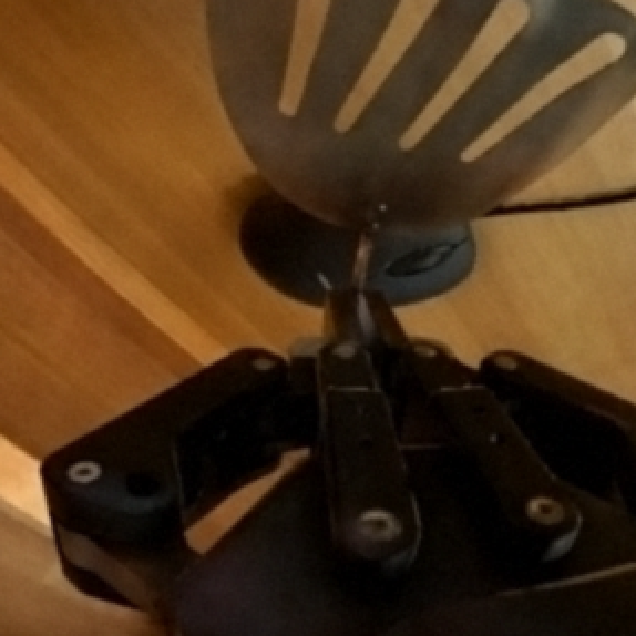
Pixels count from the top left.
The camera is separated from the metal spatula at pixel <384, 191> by 13.8cm.
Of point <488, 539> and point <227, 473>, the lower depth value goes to point <488, 539>.
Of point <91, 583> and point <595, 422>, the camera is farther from point <595, 422>.
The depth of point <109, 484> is 8.1cm.
